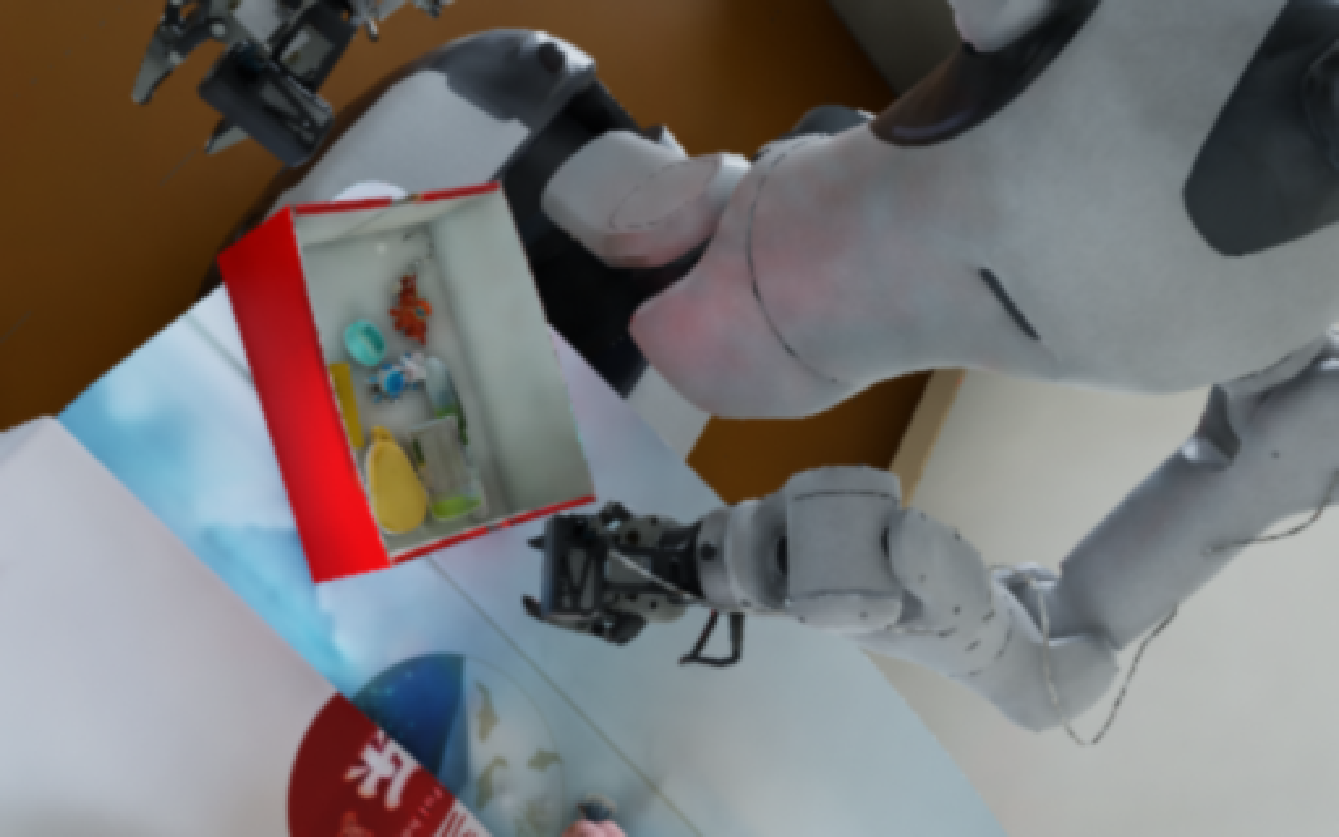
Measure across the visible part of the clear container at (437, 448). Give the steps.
Physical size ≈ 6.3 cm
Opposite edges: (428, 421), (453, 496)
Size in the image = √((453 - 428)² + (496 - 421)²) = 79 px
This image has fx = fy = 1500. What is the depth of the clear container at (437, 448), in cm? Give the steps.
Distance from the camera = focal length × physical size / size in the image = 1500 × 6.3 / 79 = 119.6 cm
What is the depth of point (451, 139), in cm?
180.0
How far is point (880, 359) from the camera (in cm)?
125.5
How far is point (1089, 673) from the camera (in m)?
1.184
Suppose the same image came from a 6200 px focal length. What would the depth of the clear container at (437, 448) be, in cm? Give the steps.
Distance from the camera = focal length × physical size / size in the image = 6200 × 6.3 / 79 = 494.4 cm
